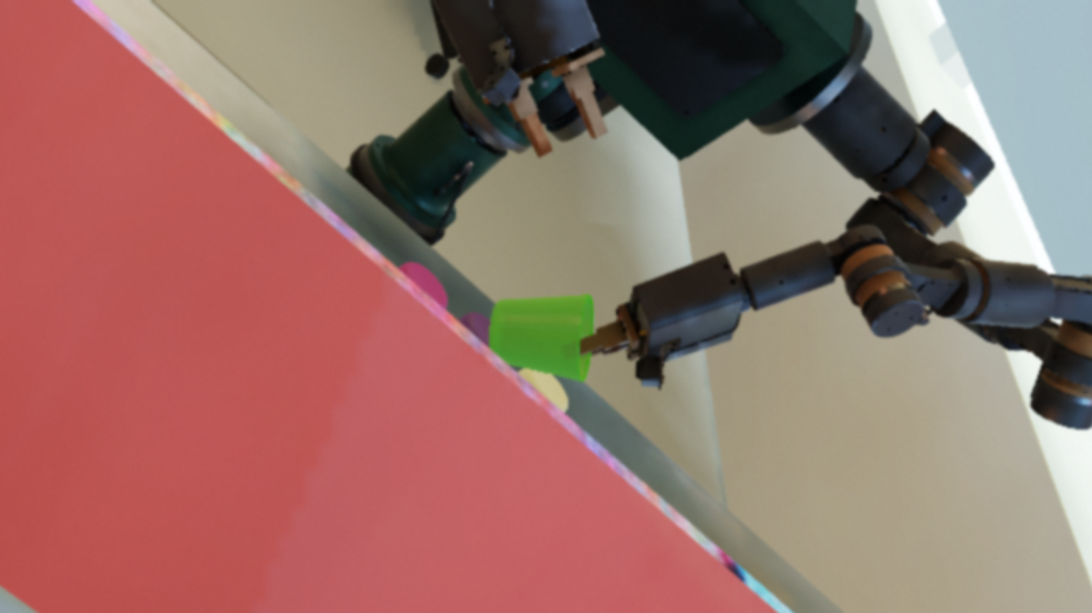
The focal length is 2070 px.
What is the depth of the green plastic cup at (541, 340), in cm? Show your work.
Real size ≈ 6.6 cm
Endpoints: (541, 297), (541, 371)
Apparent size = 371 - 297 = 74 px
Depth = focal length · real size / apparent size = 2070 · 6.6 / 74 = 184.6 cm
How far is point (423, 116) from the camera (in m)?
2.392
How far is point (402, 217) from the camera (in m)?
2.388
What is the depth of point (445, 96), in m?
2.378
